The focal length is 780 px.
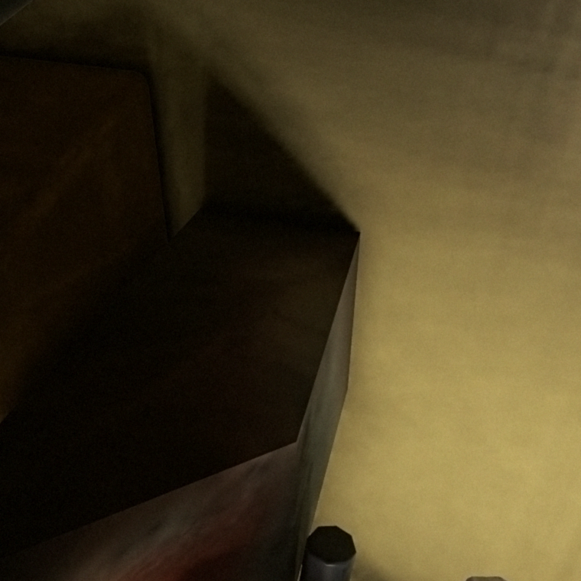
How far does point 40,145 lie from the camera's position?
16.0cm

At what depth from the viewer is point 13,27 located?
0.190 metres

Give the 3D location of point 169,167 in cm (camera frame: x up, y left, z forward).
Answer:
(3.3, 3.2, 20.6)

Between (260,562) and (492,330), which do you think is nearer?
(260,562)

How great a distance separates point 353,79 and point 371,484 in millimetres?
151

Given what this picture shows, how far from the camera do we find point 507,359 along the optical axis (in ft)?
0.725

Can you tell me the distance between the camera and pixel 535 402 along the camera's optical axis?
0.751 ft

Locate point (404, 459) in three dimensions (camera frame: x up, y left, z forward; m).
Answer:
(-0.056, -0.037, 0.261)

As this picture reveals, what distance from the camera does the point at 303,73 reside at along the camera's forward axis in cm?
17.9

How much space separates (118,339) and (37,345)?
18mm

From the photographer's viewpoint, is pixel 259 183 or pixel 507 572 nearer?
pixel 259 183

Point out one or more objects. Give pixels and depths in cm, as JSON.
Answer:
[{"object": "dark angular container", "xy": [80, 568], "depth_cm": 12.3}]

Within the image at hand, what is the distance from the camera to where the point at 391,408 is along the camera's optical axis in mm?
246

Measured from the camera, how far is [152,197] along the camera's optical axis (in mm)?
202

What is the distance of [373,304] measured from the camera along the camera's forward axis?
220 millimetres

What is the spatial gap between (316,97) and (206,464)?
9.0 cm

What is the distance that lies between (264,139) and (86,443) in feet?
0.315

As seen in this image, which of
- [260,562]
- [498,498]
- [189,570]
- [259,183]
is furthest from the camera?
[498,498]
